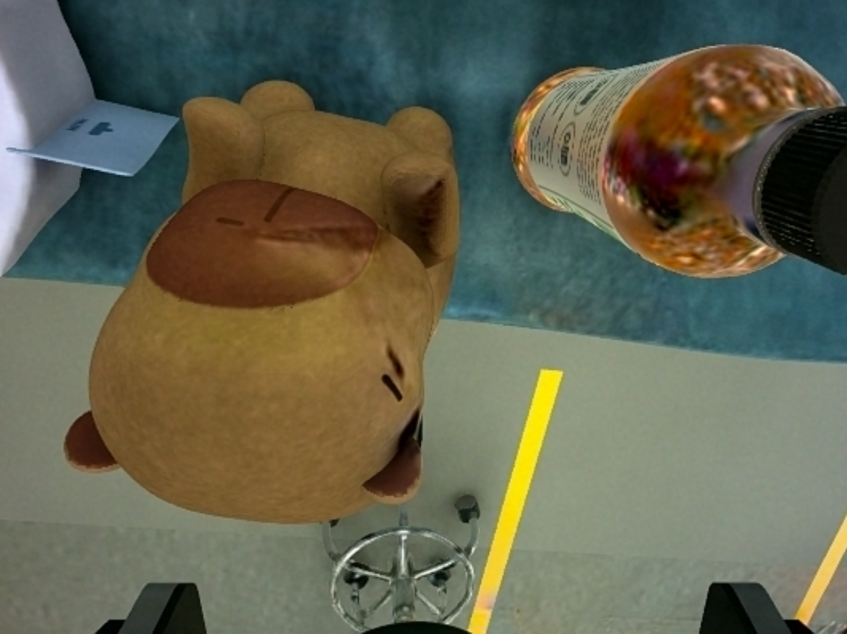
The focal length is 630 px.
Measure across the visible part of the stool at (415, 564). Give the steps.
True span ~ 24.5 cm
Edge pixels: (333, 564), (471, 564)
Span in pixels = 471 - 333 = 138 px
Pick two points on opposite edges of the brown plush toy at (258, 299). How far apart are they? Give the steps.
True span ~ 8.7 cm
Edge pixels: (133, 276), (433, 333)
Span in pixels = sqrt((433 - 133)**2 + (333 - 276)**2) = 305 px
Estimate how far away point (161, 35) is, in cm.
28.4
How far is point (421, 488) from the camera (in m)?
1.284
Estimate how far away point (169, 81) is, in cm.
29.1
